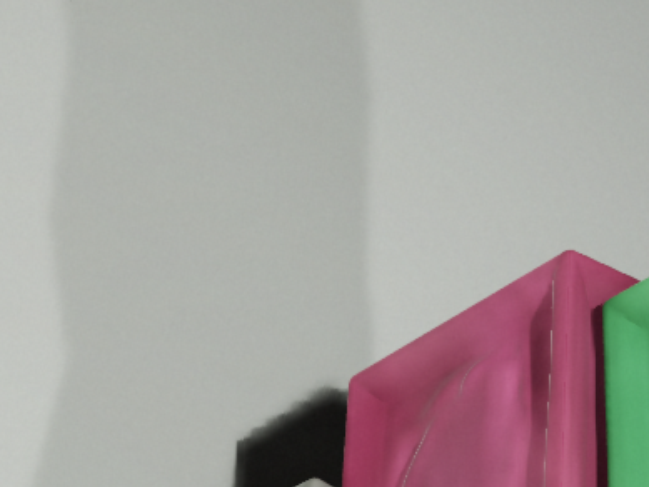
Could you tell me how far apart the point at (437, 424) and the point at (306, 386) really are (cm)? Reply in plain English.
roughly 9.2 cm
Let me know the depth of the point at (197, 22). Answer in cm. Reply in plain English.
Estimated at 77.3 cm.
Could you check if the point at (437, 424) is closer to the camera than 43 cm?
no
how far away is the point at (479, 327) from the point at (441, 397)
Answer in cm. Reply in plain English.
They're about 1.3 cm apart.
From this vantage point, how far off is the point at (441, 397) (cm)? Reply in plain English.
Its depth is about 67.0 cm.
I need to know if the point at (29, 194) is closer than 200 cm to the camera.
yes
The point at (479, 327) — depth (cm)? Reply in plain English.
Around 66.6 cm.
